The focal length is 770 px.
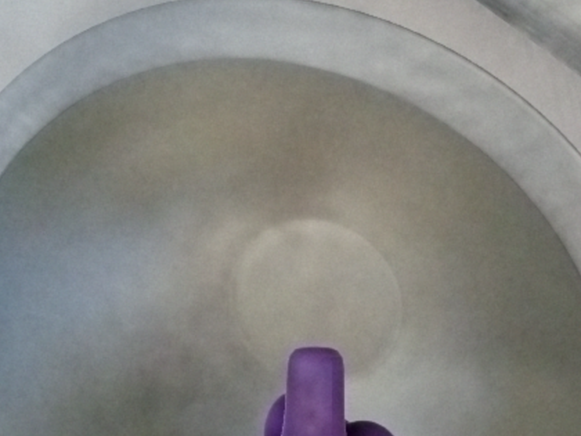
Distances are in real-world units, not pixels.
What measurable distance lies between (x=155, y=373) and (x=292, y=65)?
113 millimetres

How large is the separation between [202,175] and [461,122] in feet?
0.280

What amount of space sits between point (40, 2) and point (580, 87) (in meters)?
0.101

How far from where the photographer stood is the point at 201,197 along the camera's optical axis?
205 millimetres

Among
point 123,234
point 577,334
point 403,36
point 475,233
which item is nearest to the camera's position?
point 403,36

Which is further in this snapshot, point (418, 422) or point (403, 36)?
point (418, 422)

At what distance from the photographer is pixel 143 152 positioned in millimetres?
187

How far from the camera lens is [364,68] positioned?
135 mm

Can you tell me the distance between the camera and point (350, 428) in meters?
0.124

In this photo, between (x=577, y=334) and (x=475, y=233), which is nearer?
(x=577, y=334)

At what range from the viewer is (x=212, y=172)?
0.200 m

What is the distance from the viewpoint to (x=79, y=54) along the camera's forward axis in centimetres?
14.8

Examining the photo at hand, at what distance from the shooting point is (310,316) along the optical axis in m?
0.216

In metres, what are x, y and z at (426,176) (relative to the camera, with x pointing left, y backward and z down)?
(-0.032, -0.179, -0.010)

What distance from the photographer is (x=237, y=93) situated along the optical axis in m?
0.170

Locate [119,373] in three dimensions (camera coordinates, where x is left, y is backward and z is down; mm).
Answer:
(48, -215, 43)

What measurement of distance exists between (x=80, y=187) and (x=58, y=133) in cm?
2.6

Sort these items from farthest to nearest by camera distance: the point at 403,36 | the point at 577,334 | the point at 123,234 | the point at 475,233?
the point at 123,234 → the point at 475,233 → the point at 577,334 → the point at 403,36

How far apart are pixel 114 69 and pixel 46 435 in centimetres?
10.3

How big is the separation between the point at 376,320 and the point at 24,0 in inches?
4.74

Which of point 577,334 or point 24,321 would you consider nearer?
point 577,334

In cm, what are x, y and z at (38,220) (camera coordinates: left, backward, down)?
(6.1, -18.4, 0.1)

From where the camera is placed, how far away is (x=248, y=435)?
0.730 ft
